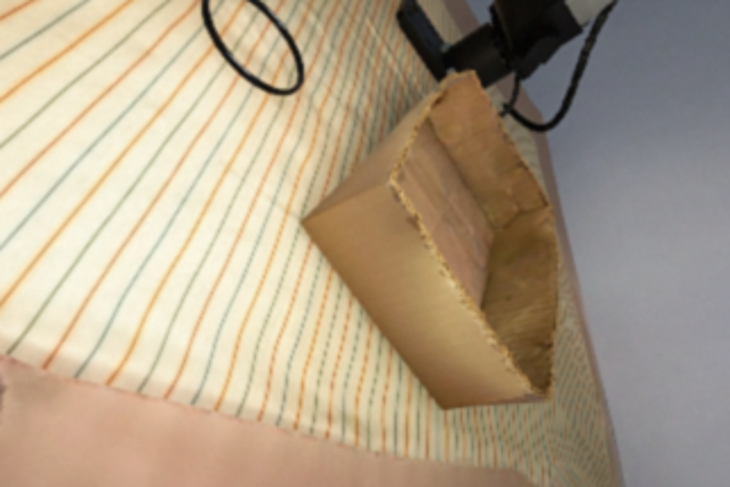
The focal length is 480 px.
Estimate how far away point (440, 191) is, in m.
0.408
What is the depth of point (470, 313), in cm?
23.3
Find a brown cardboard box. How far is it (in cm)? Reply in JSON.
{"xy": [479, 300], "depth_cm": 38.7}
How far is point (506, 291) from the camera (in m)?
0.389
